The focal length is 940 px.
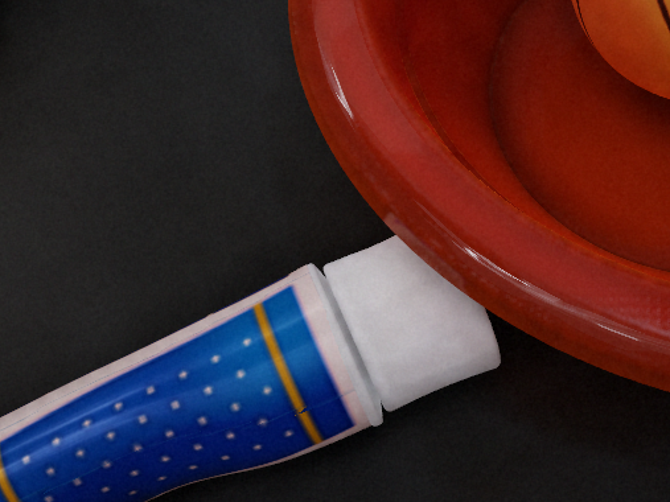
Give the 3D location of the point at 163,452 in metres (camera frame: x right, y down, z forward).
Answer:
(-0.030, 0.035, 0.163)

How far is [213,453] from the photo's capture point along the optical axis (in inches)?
6.54

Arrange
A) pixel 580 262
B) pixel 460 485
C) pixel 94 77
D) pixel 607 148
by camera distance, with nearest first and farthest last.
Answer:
pixel 580 262 < pixel 460 485 < pixel 607 148 < pixel 94 77

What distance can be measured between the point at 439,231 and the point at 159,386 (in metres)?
0.06

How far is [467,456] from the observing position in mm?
188

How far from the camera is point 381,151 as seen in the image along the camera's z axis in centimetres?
15.7

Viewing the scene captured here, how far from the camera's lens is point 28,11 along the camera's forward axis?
9.62 inches

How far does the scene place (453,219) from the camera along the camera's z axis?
0.15 metres

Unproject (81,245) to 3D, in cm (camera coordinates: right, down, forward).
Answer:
(-5.9, -0.1, 21.4)

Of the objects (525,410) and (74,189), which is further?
(74,189)

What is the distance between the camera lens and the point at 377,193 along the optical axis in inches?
6.18

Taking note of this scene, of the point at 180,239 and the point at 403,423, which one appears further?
the point at 180,239

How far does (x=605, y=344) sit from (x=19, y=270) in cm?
13.4

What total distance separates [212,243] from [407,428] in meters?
0.06

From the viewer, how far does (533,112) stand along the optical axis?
0.22m

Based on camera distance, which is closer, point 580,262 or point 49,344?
point 580,262

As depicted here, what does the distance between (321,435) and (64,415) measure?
4.6 centimetres

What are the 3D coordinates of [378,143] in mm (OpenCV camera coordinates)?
(7, -18, 158)

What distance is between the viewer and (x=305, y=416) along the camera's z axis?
16.6 cm

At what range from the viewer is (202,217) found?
0.21 m

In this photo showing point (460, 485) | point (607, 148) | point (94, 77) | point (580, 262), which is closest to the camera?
point (580, 262)

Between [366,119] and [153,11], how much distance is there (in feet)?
0.34

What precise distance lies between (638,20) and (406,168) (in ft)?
0.19
